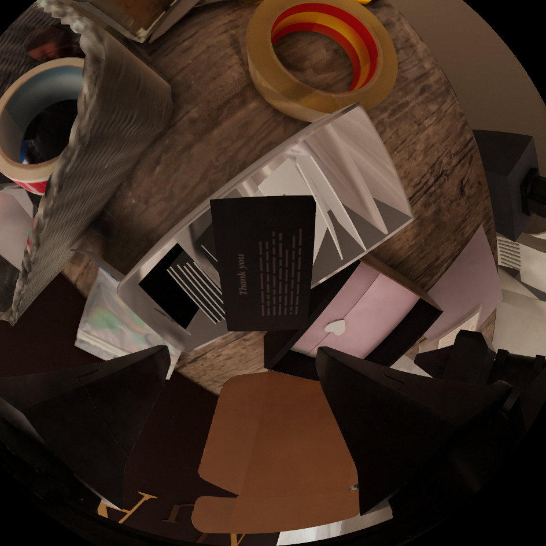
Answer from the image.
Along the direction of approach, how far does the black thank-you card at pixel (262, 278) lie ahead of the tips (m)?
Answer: 0.043 m in the pointing direction.
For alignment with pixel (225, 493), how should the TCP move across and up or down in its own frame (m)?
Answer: To center pixel (225, 493) on the tool axis, the gripper moves 0.038 m left and 0.384 m down.
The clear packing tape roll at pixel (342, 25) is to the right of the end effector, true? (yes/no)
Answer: yes
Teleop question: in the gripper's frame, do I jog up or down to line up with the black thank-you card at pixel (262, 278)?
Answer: It's up.
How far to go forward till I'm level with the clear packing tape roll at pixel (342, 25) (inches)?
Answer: 2.2 in in the pointing direction.
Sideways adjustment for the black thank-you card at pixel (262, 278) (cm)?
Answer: About 1.1 cm right.
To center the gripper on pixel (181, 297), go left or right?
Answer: Left, I think.
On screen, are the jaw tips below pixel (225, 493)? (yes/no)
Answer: No.
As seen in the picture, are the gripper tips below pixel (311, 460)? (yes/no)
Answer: No.
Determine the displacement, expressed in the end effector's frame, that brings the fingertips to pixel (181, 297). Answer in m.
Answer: Move the gripper 0.057 m left, 0.013 m down and 0.096 m forward.
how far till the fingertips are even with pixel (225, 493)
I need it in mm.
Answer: Approximately 59 mm.
